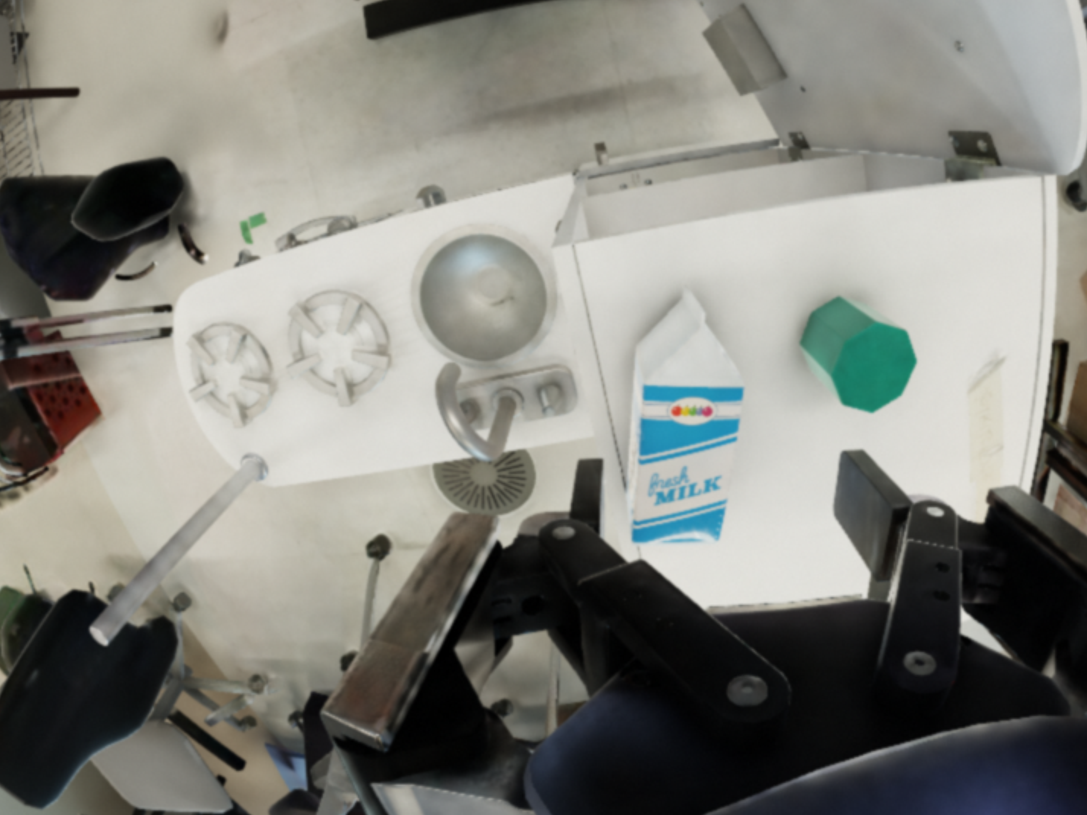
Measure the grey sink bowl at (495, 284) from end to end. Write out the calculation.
Physical size: about 16.4 cm
Edge pixels: (411, 296), (556, 296)
Size in pixels = 556 - 411 = 145 px
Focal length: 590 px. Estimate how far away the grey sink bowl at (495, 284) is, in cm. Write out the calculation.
Distance = focal length * physical size / size in pixels = 590 * 16.4 / 145 = 66.7 cm
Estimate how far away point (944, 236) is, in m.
0.236
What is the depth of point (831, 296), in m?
0.246
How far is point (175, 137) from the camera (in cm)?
94.2
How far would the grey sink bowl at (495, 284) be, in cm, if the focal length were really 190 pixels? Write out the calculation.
Distance = focal length * physical size / size in pixels = 190 * 16.4 / 145 = 21.5 cm
